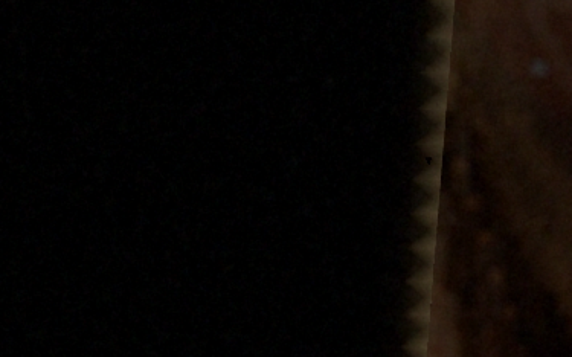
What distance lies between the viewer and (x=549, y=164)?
2.089 metres

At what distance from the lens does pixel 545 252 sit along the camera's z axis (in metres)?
2.114

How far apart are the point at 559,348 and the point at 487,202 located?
310 millimetres

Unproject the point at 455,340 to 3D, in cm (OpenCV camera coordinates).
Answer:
(16.9, 16.2, 253.6)

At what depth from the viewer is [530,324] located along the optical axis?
2.181 meters

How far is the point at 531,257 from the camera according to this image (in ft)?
7.114

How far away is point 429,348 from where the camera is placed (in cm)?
268.8

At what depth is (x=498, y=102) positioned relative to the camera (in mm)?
2296

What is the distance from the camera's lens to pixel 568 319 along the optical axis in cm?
203.6

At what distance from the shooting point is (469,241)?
245.1cm

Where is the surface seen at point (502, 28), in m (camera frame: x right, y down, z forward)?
(0.194, -0.135, 2.267)

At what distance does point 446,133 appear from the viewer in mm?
2560

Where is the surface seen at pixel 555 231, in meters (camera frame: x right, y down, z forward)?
(0.221, 0.043, 2.072)
